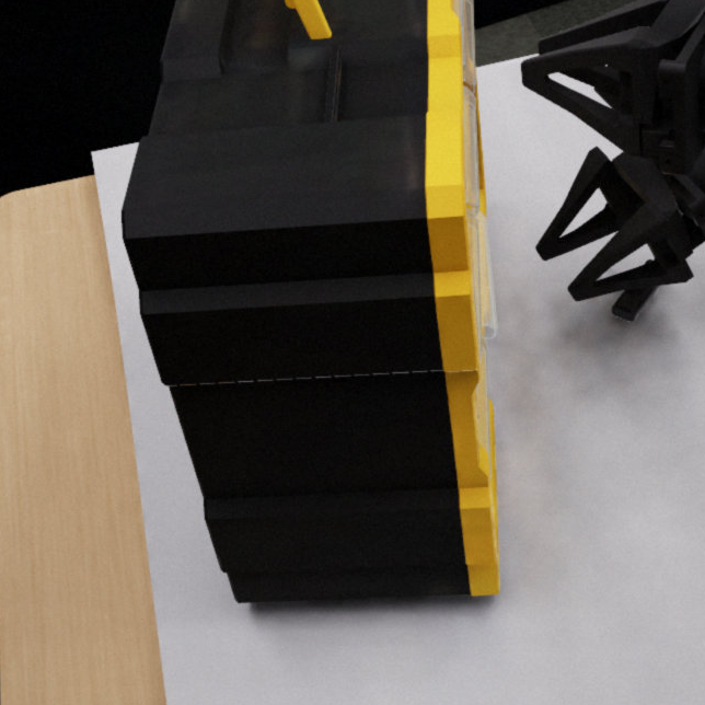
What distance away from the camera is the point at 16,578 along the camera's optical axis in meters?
0.928

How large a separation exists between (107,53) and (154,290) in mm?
1540

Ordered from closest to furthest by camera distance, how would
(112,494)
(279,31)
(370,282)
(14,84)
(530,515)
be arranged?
1. (370,282)
2. (279,31)
3. (530,515)
4. (112,494)
5. (14,84)

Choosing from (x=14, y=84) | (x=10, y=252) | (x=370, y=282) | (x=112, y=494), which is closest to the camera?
(x=370, y=282)

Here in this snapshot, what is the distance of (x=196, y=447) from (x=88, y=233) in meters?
0.481

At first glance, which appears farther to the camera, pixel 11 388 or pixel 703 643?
pixel 11 388

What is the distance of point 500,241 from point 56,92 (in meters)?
1.250

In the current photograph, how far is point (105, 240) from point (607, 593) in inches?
20.32

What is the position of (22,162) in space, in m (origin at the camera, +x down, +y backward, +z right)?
(-0.298, -2.211, -0.517)

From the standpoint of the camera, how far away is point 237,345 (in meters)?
0.679

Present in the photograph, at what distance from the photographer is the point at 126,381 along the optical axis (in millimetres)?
1017

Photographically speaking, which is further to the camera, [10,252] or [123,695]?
[10,252]

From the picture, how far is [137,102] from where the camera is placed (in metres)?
2.183

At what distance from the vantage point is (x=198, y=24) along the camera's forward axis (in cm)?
75.3

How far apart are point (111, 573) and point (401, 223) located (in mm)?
396

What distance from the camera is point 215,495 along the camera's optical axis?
0.772m

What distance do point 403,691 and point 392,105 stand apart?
0.335m

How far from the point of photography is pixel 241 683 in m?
0.824

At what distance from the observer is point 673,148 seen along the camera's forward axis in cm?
71.1

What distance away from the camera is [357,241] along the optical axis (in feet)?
2.099

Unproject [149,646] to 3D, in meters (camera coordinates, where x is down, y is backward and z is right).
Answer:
(0.182, -0.877, -0.126)

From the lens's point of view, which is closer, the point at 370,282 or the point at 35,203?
the point at 370,282

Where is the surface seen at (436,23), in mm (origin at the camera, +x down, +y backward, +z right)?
(-169, -723, 43)
